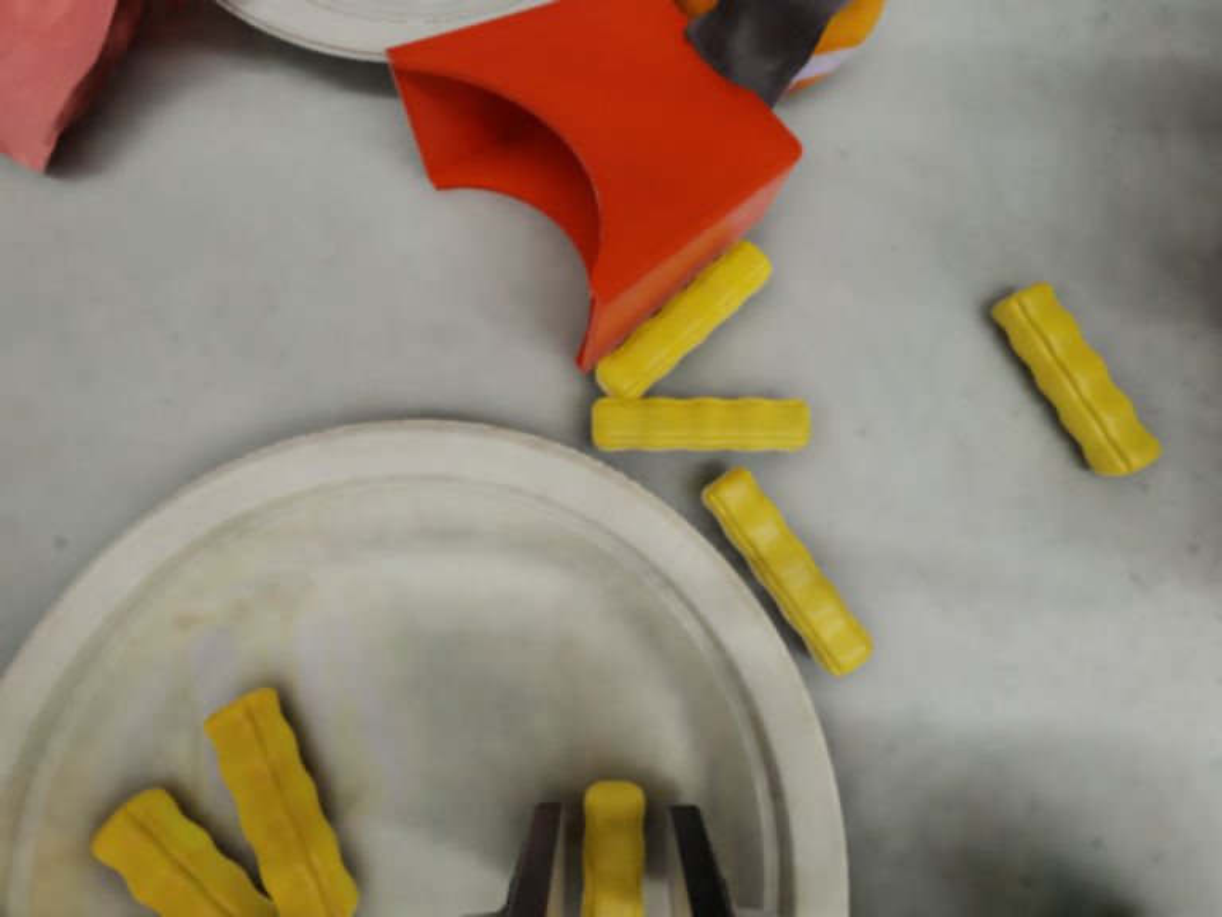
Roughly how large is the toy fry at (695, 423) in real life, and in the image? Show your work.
Real span ≈ 5.2 cm
Edge pixels: (592, 423), (809, 423)
Span in the image = 809 - 592 = 217 px
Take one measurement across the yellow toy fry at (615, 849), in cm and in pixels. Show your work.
Real span ≈ 1.3 cm
Edge pixels: (584, 849), (644, 849)
Span in the image = 644 - 584 = 60 px
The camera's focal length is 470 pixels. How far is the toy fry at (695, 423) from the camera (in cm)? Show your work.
Distance from the camera = focal length · real span / span in the image = 470 · 5.2 / 217 = 11.3 cm
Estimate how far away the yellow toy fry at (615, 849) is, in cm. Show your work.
Distance from the camera = focal length · real span / span in the image = 470 · 1.3 / 60 = 10.2 cm
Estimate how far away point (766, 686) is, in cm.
9.6
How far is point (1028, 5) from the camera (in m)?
0.142
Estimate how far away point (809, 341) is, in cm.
12.8
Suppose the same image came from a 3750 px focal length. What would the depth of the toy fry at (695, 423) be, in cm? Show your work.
Distance from the camera = focal length · real span / span in the image = 3750 · 5.2 / 217 = 89.9 cm
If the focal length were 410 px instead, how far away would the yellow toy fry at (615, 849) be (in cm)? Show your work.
Distance from the camera = focal length · real span / span in the image = 410 · 1.3 / 60 = 8.9 cm
